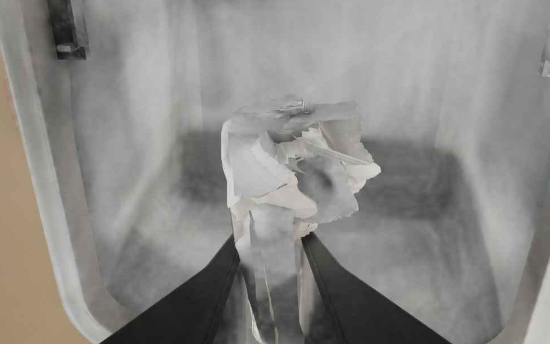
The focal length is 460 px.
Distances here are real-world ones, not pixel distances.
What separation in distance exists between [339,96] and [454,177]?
2.65 inches

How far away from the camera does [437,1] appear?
198 millimetres

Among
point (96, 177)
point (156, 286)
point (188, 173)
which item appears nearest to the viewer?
point (96, 177)

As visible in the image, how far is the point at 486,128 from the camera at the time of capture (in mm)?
185

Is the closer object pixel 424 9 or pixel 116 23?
pixel 116 23

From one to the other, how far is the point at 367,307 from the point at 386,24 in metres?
0.158

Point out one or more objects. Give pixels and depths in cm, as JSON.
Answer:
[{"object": "white crumpled tissue", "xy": [258, 153], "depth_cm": 8.5}]

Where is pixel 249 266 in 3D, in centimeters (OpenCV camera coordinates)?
(-0.5, 2.0, 9.7)

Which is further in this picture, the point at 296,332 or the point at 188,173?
the point at 188,173

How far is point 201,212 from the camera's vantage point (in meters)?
0.237

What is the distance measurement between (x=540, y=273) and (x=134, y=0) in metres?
0.166

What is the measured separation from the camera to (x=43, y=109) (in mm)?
123

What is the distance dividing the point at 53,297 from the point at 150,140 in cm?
17.9

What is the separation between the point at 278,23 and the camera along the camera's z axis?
211 millimetres

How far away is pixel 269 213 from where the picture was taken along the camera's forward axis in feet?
0.301

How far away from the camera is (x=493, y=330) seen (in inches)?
6.16

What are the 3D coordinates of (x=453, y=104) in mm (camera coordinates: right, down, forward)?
(82, -31, 214)

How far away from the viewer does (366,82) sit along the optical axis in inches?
8.53
